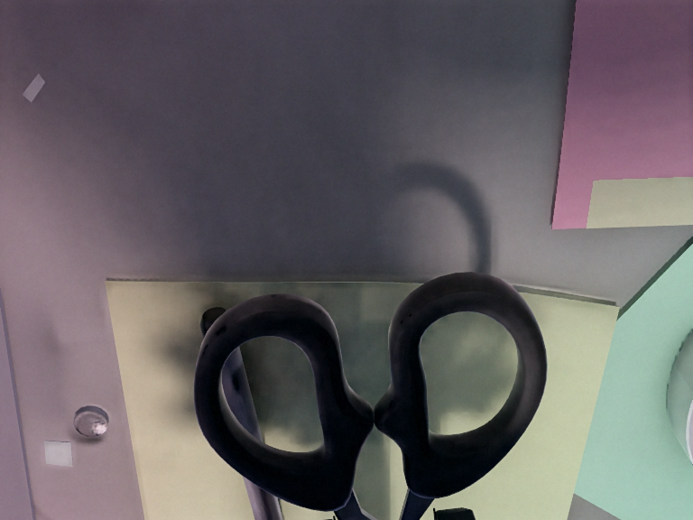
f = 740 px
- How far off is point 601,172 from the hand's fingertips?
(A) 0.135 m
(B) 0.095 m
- (B)
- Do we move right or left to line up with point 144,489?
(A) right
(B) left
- (B)
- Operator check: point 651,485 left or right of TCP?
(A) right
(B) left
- (A)
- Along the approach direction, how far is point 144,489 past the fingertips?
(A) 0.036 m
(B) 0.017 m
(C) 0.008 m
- (A)
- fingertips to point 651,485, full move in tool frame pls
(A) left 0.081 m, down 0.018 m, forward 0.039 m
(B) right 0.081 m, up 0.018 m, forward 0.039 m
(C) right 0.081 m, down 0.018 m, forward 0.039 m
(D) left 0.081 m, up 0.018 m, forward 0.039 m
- (C)
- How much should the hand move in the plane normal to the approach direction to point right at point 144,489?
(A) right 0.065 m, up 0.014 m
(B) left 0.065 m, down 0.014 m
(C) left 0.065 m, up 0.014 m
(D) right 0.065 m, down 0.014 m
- (B)
